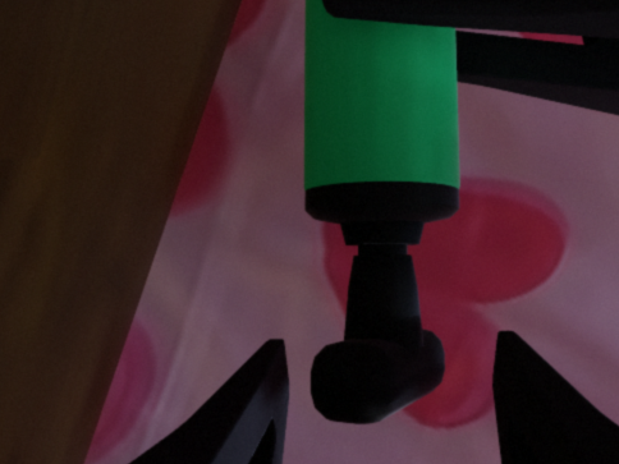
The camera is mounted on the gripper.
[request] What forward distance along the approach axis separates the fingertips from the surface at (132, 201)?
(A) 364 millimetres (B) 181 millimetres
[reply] B
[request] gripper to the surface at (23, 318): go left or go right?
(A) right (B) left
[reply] B
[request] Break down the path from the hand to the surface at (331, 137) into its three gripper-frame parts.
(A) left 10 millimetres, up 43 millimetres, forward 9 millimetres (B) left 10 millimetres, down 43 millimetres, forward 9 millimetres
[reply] A
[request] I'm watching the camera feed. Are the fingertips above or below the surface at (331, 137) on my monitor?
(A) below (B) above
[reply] A
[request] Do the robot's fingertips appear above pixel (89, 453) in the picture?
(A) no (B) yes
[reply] B
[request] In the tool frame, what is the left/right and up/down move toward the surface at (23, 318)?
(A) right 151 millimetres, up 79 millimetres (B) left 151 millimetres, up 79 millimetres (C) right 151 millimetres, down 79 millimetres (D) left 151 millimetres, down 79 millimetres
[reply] D
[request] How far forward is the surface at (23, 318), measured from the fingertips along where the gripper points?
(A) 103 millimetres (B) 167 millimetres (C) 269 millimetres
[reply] A
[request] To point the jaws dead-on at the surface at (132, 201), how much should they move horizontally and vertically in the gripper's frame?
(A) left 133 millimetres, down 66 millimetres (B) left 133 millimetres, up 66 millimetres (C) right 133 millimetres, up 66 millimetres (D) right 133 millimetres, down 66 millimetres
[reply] A
